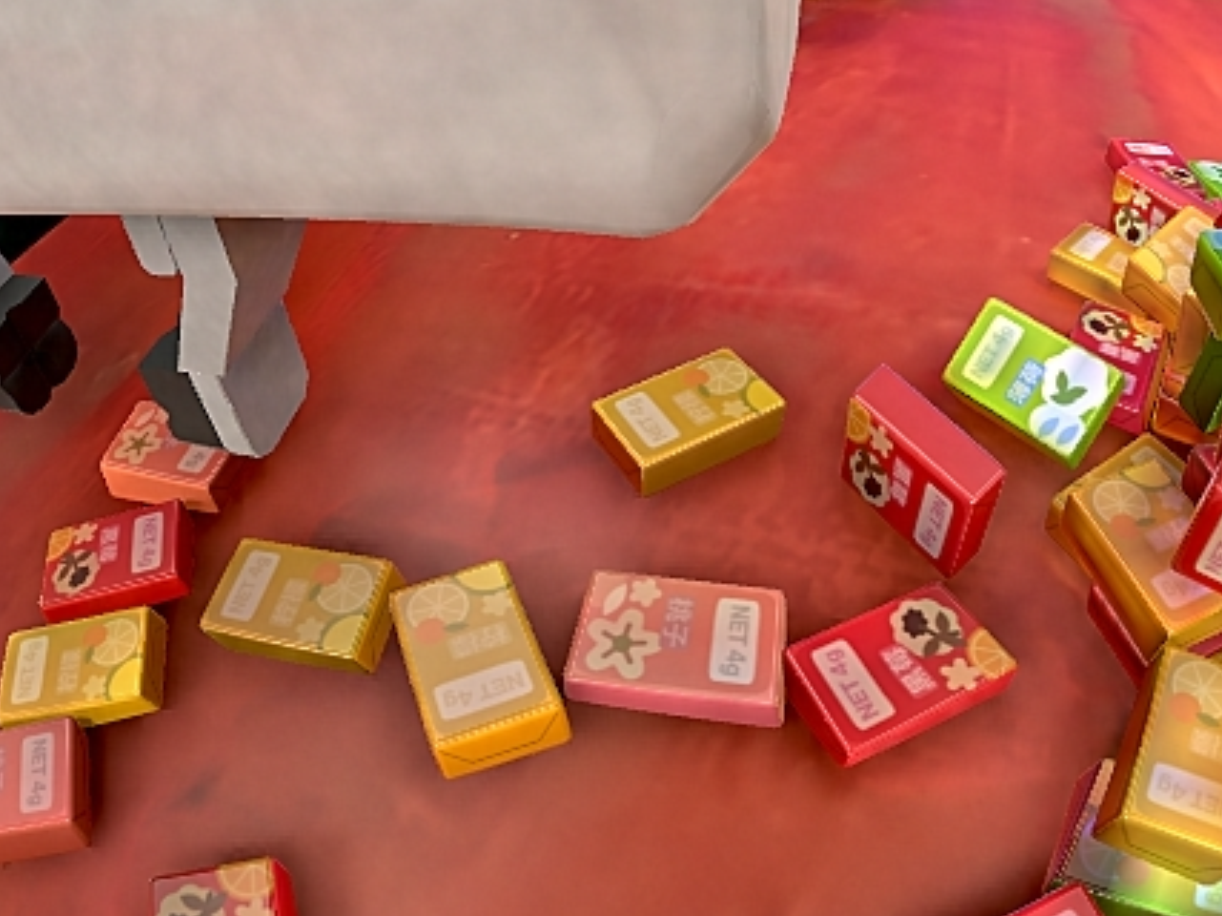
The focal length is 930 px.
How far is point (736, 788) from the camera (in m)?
0.103
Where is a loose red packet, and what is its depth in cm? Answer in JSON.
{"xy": [922, 642], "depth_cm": 10.8}
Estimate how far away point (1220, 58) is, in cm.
26.6
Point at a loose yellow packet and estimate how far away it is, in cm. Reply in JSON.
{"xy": [685, 405], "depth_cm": 14.2}
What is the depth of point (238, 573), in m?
0.121
